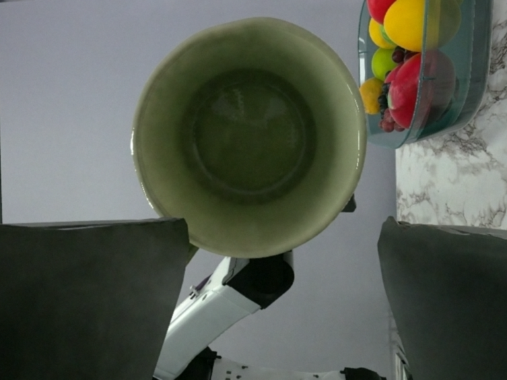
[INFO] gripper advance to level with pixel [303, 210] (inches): 1.9
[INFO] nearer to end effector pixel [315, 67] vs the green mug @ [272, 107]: pixel [315, 67]
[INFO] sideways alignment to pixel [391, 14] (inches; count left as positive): -4.8
